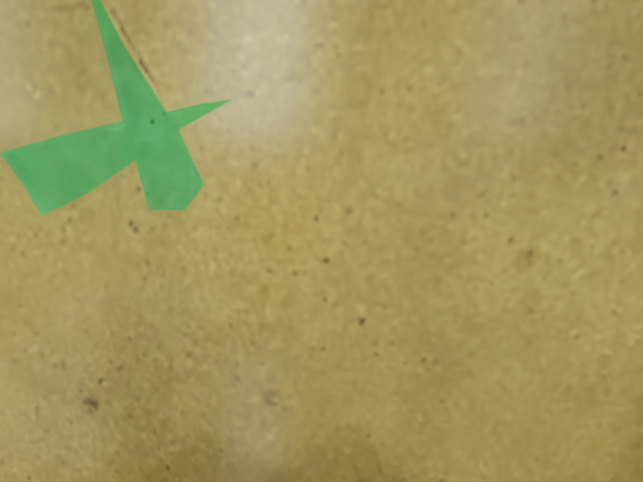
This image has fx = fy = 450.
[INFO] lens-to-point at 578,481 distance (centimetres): 19.5
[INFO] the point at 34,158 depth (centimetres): 13.8
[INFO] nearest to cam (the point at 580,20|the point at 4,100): point at 4,100
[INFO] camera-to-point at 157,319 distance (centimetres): 15.4
